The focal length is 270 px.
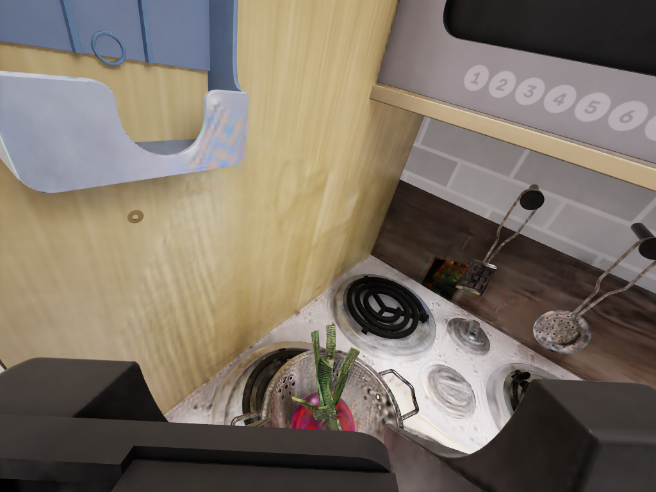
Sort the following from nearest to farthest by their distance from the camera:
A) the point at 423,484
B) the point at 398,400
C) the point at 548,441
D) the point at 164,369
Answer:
the point at 548,441 < the point at 423,484 < the point at 164,369 < the point at 398,400

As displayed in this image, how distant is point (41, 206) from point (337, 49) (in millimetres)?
165

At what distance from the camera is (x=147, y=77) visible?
0.10 meters

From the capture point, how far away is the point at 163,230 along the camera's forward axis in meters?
0.13

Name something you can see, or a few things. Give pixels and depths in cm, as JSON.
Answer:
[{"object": "stove knob", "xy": [462, 393], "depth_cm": 27.0}, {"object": "metal strainer", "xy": [580, 325], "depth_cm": 27.4}, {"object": "metal slotted spatula", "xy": [473, 288], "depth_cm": 32.4}]

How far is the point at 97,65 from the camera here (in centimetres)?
8.6

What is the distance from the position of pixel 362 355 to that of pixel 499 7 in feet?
0.98

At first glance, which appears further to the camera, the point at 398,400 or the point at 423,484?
the point at 398,400

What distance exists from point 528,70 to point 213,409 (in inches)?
12.42

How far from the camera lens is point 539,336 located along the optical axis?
0.29 metres

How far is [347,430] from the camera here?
191mm

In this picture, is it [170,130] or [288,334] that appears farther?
[288,334]

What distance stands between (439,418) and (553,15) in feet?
1.02

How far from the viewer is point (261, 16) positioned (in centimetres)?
11.9

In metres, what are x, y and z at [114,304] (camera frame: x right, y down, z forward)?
(-0.103, 0.028, 0.131)

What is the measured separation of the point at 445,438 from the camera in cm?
23.3

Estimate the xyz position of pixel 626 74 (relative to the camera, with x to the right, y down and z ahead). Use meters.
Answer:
(0.153, -0.088, 0.139)

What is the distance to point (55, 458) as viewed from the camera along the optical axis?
2.8 cm
